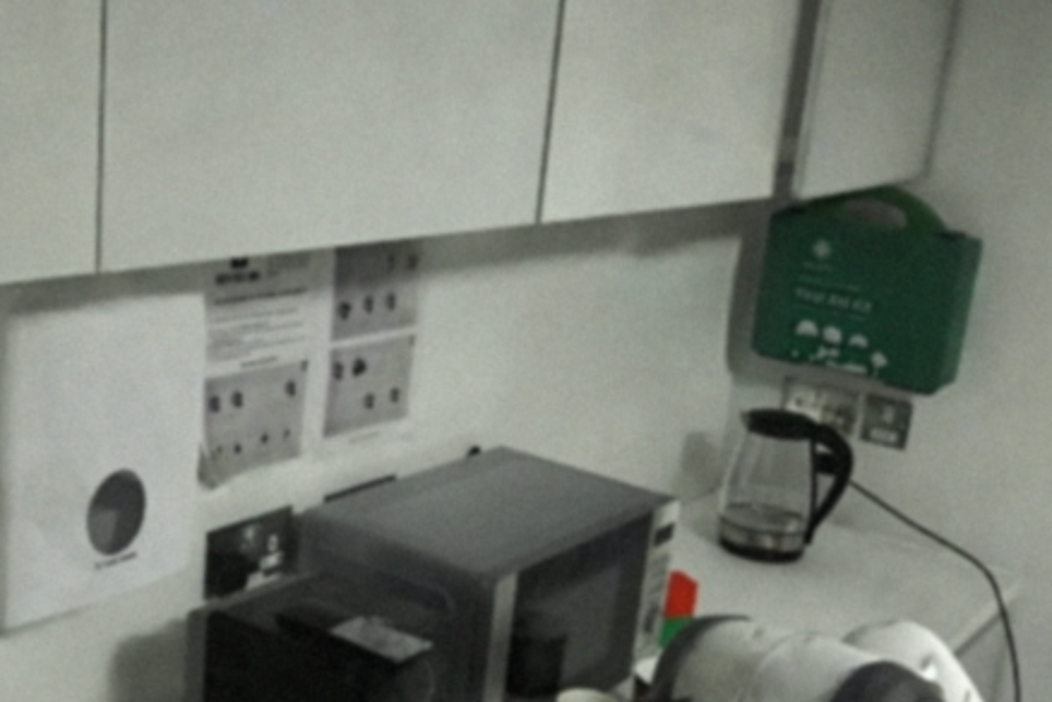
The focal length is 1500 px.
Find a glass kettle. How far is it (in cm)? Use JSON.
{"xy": [779, 453], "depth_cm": 246.7}
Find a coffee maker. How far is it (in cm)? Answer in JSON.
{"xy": [282, 669], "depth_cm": 149.3}
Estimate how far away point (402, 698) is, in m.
1.446
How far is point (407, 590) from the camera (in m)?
1.717
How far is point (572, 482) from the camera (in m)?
1.999
